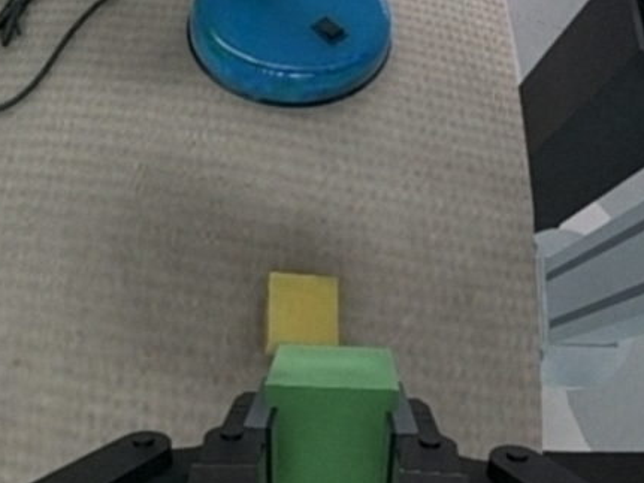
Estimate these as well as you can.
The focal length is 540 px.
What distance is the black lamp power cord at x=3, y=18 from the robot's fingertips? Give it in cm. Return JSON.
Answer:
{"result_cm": 36.4}
